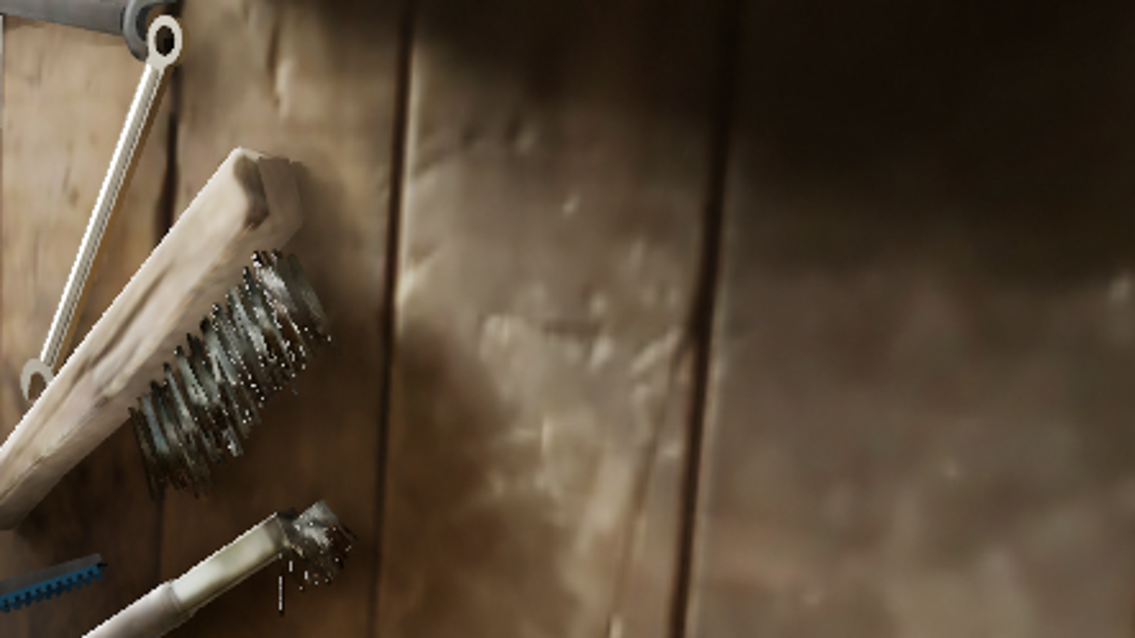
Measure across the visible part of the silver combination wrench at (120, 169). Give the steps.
True size ~ 15.4 cm
Edges: (43, 378), (177, 18)
Apparent size = sqrt((177 - 43)**2 + (378 - 18)**2) = 384 px
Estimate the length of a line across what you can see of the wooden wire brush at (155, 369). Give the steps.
True size ~ 6.4 cm
Edges: (97, 323), (233, 430)
Apparent size = sqrt((233 - 97)**2 + (430 - 323)**2) = 173 px
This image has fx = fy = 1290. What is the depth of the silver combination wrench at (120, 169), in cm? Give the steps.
Distance = focal length * true size / apparent size = 1290 * 15.4 / 384 = 51.7 cm
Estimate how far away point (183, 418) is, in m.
0.445
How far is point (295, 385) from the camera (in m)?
0.431
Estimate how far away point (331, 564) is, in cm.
42.8
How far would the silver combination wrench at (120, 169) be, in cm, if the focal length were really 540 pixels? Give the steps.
Distance = focal length * true size / apparent size = 540 * 15.4 / 384 = 21.7 cm
